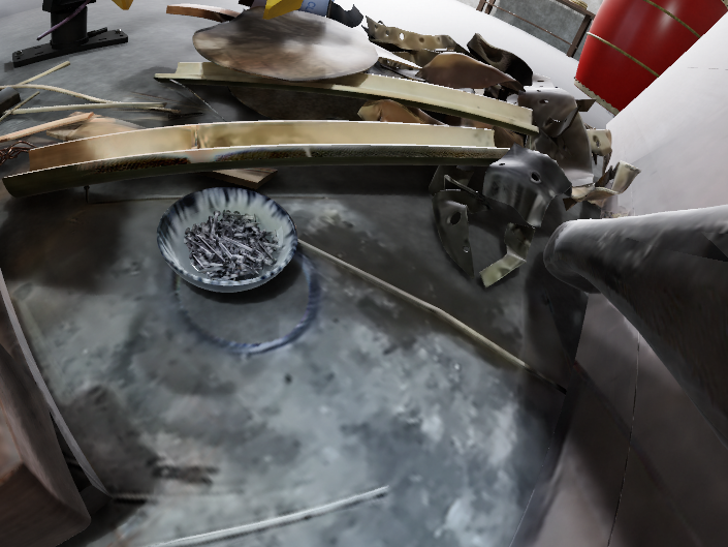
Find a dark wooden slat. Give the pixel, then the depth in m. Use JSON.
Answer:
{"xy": [5, 97], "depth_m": 0.276}

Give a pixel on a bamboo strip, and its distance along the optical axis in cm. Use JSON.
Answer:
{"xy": [77, 118], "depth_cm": 28.8}

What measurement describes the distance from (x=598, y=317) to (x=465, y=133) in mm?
210

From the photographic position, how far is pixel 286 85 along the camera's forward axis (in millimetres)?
370

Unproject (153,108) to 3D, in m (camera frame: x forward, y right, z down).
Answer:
(0.351, -0.224, -0.177)

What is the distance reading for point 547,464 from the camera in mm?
190

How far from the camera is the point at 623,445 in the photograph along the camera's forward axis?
0.154 m

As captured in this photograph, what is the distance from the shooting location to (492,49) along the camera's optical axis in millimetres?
450

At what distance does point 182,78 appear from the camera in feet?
1.244

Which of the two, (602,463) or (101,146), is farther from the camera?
(101,146)

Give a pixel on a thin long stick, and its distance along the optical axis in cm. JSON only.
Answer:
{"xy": [347, 266], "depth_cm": 27.2}

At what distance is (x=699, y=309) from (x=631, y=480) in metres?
0.096

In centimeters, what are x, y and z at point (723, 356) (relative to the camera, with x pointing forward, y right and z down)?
(7.5, 10.0, 2.3)

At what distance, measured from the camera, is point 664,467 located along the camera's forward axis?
12.0cm

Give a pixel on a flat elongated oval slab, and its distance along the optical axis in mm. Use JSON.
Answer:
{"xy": [335, 42], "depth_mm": 411}

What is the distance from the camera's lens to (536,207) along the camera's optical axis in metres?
0.286

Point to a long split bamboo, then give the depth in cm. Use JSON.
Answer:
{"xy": [242, 138], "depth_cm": 29.1}

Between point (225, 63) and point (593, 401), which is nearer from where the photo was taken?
point (593, 401)

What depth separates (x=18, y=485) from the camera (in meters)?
0.061

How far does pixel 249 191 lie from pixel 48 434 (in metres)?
0.197

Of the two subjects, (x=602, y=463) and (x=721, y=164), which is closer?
(x=602, y=463)

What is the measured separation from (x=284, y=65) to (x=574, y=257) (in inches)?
12.67
